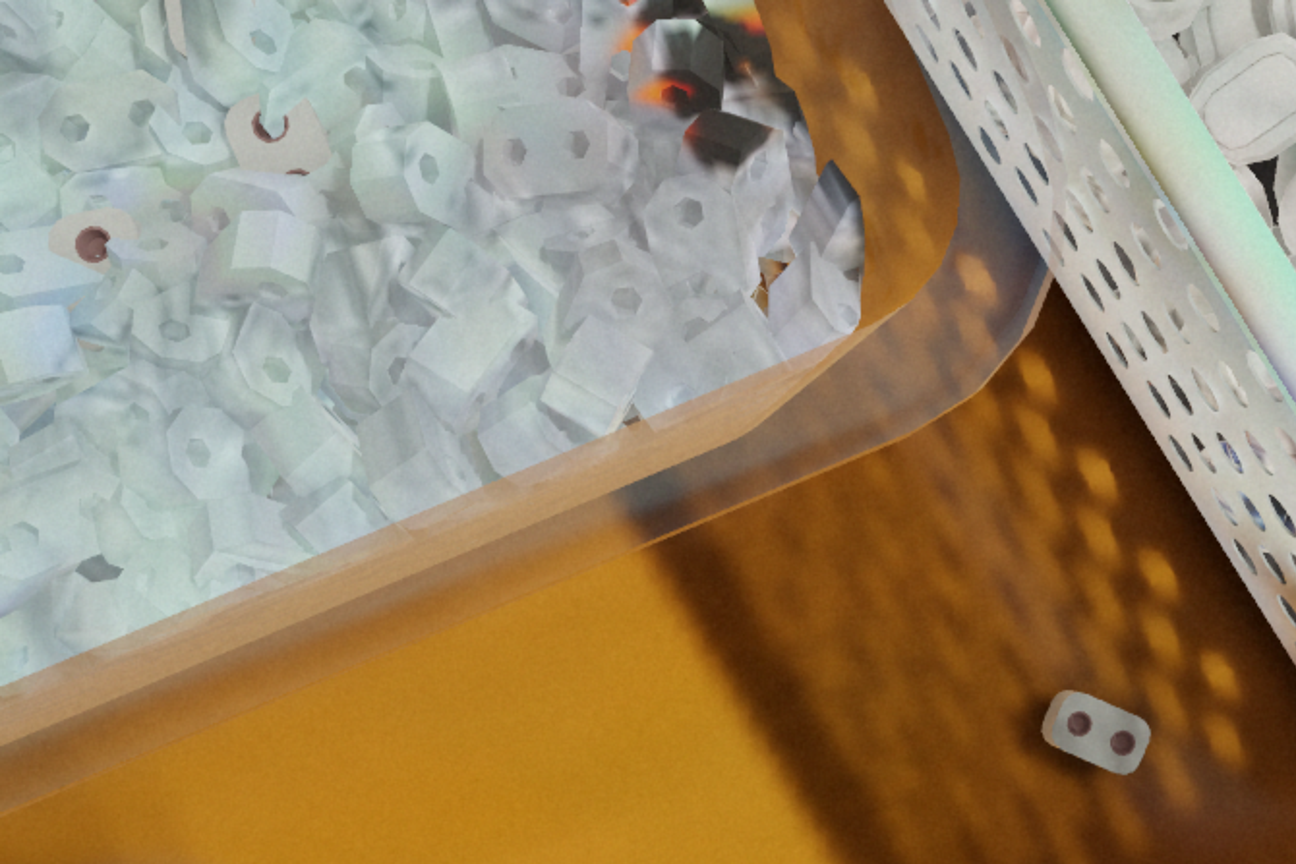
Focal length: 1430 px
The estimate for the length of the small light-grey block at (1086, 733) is 1.8cm.
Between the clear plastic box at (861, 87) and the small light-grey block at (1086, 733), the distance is 14.3cm.
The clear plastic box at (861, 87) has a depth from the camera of 14.7cm.
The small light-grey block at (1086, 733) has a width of 1.1cm.
